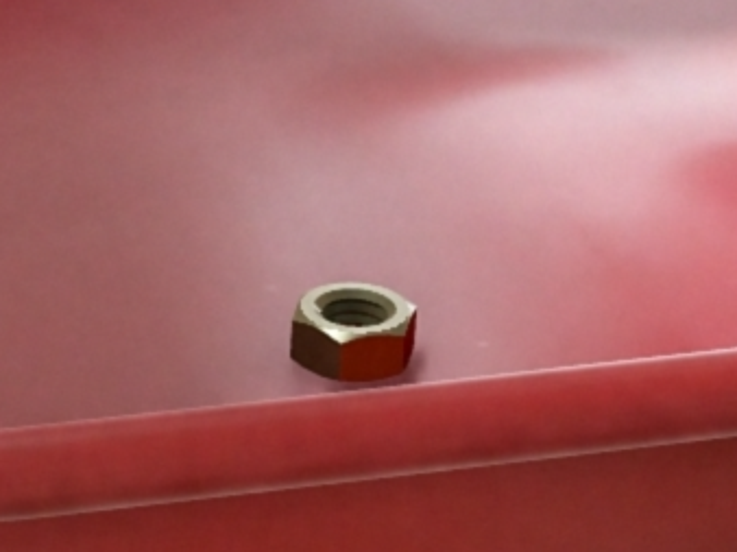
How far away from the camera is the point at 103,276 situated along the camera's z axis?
0.510 metres

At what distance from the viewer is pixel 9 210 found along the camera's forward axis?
0.523 m

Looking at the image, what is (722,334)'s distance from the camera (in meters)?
0.505

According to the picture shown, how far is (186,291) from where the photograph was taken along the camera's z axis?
508 millimetres

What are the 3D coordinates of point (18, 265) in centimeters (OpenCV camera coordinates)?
(-3.8, -0.1, 51.1)

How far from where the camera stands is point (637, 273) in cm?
51.7

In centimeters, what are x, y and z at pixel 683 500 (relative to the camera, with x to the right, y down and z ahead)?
(2.9, 2.0, 42.7)

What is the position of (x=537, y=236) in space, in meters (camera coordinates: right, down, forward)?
(0.019, -0.004, 0.524)

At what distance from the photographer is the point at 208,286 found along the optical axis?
509 millimetres

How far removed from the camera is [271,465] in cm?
39.9

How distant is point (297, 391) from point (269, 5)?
0.324ft

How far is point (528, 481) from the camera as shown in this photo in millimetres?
419

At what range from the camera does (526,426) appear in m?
0.406
